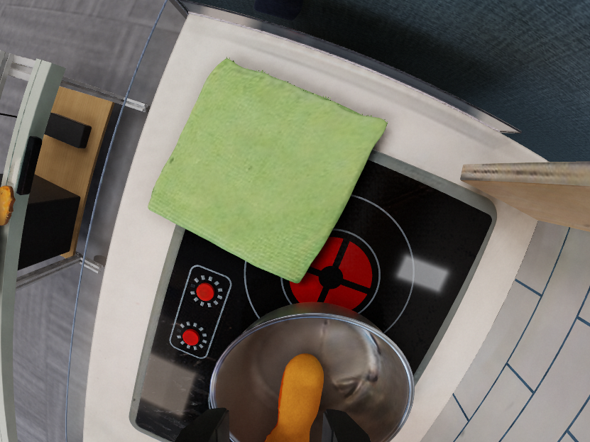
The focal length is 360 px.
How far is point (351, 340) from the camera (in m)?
0.22
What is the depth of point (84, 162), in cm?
80.0
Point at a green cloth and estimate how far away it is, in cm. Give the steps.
Pixel: (284, 191)
Opposite edges: (184, 126), (345, 205)
Span in pixels = √((345 - 184)² + (205 - 126)²) = 179 px
Physical span ≈ 10.8 cm
Distance from the camera = focal length · physical span / span in pixels = 360 · 10.8 / 179 = 21.7 cm
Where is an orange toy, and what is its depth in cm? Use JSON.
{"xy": [301, 382], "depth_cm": 19.9}
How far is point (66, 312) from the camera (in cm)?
95.2
